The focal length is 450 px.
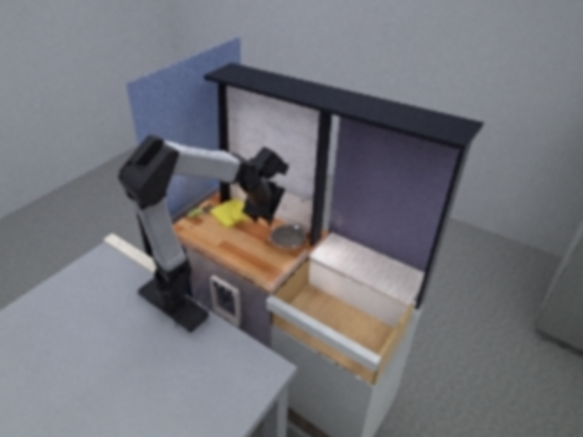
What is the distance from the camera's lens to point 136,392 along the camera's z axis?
0.926m

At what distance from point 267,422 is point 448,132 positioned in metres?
0.789

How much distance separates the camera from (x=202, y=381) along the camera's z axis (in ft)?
3.138

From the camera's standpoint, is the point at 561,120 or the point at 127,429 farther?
the point at 561,120

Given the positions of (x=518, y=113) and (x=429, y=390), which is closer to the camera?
(x=429, y=390)

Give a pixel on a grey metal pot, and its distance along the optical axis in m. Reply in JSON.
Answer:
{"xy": [295, 234], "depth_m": 1.338}

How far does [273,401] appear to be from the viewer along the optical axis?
94.5 cm

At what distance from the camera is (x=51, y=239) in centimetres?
258.9

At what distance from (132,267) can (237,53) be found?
72.2cm

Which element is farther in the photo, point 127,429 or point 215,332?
point 215,332

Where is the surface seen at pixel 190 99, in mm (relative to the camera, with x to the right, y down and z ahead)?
(-299, -346, 1246)

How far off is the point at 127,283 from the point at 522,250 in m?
2.296

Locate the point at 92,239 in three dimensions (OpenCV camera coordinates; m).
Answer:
(-1.234, 0.130, 2.606)

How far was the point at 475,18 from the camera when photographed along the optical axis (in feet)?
7.365

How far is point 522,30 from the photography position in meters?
2.176

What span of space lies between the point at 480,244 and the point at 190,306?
6.842 ft

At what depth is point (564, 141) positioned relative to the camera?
234.5 cm

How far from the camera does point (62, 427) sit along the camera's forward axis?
2.812 ft
